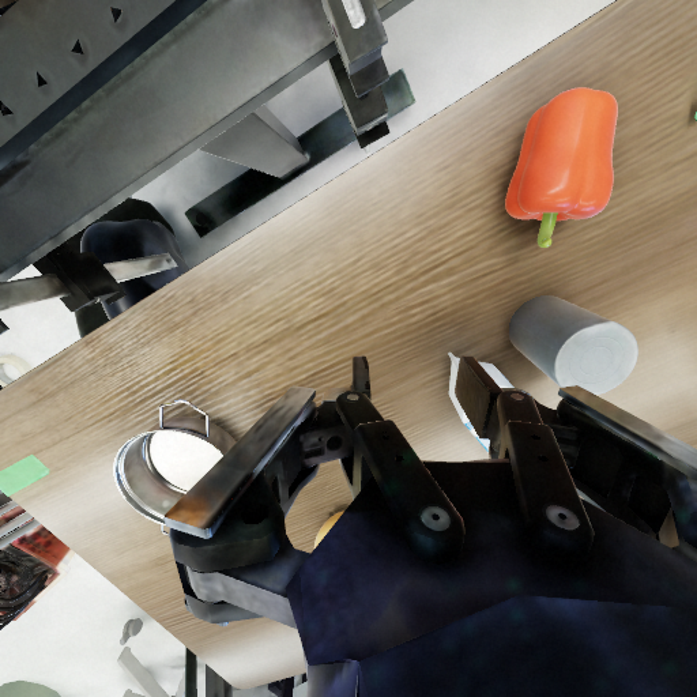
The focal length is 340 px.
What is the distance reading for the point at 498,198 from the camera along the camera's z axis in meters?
0.21

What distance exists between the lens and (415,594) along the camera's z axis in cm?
6.1

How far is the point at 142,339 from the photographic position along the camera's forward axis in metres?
0.25

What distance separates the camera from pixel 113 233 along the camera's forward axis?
0.52m

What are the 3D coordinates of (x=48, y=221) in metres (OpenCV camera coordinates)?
(-0.180, -0.076, 0.202)

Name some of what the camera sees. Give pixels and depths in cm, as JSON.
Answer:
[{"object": "grey cylinder", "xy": [581, 362], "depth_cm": 18.1}, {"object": "red pepper", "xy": [581, 185], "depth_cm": 16.5}]

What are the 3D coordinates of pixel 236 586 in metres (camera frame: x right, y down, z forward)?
(-0.023, 0.050, 0.070)

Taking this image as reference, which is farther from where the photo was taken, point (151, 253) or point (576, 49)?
point (151, 253)

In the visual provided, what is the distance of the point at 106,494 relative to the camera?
1.023 ft

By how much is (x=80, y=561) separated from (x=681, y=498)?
1991mm

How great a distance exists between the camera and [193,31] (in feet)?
0.55

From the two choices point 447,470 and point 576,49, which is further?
point 576,49

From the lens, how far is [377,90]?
0.653ft

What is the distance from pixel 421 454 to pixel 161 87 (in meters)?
0.29

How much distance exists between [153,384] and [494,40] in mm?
958

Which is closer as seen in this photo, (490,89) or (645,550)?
(645,550)

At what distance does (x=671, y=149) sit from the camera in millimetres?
195

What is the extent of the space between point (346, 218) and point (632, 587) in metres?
0.21
